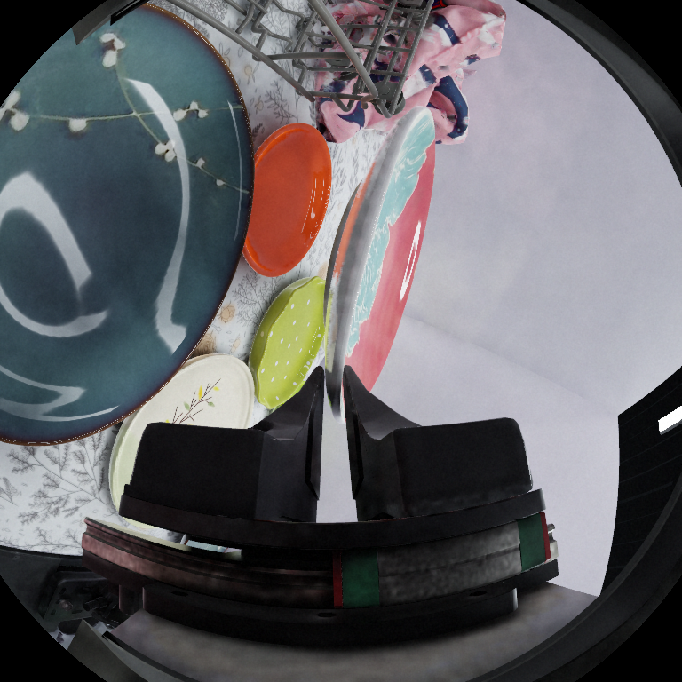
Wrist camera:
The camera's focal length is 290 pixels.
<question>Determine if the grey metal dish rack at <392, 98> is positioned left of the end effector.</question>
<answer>No.</answer>
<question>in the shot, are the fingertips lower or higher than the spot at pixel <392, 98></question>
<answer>Lower.</answer>
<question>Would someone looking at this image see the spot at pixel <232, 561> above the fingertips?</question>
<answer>No.</answer>
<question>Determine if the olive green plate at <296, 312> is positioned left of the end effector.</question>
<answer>Yes.</answer>
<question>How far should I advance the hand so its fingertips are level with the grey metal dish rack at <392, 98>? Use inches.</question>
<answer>6.6</answer>
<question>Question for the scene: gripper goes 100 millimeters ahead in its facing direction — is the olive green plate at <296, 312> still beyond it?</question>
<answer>Yes.</answer>
